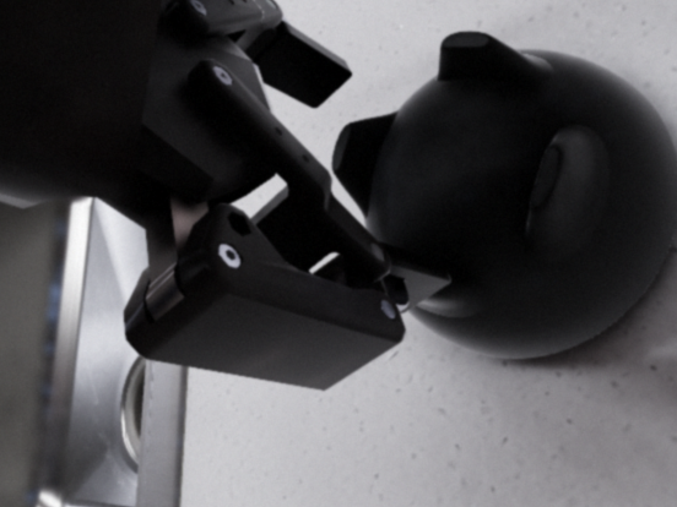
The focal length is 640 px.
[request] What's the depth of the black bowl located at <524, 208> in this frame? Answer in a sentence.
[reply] The camera is 0.199 meters from the black bowl located at <524, 208>.
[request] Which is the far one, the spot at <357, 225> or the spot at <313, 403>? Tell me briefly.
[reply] Farther: the spot at <313, 403>
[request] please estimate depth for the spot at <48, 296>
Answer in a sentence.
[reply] The camera is 0.729 meters from the spot at <48, 296>.
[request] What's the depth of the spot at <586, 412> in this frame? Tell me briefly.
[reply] Looks like 0.225 meters.
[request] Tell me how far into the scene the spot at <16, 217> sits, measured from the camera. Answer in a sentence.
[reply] It's about 0.718 meters away.
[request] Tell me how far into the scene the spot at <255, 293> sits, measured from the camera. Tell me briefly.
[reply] About 0.116 meters from the camera.
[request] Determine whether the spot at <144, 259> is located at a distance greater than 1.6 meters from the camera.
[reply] no
